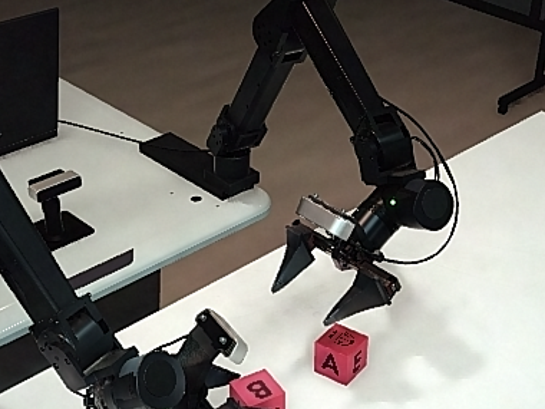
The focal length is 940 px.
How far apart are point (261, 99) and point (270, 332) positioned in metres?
0.358

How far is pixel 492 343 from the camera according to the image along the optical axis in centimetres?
126.7

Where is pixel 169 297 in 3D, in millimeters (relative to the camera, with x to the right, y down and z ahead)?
(-279, 256, 2596)

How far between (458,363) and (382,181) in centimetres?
27.4

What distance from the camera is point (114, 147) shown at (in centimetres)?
175.5

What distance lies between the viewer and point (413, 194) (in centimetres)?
111.2

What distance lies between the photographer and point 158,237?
4.916 ft

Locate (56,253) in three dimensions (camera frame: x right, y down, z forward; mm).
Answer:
(-327, 75, 1461)

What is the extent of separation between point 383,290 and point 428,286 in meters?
0.292

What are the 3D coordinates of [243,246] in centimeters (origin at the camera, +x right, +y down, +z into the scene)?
(-8.6, 12.4, 281.3)

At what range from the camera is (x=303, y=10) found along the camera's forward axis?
124.4cm

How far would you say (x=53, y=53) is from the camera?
1.661 m

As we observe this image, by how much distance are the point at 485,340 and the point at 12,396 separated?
624 mm

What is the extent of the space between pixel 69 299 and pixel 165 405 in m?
0.150

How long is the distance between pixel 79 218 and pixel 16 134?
26.8 cm

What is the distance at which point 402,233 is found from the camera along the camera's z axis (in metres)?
1.506

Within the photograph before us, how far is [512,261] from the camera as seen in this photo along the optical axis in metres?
1.436

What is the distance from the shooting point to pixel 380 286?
3.609 feet
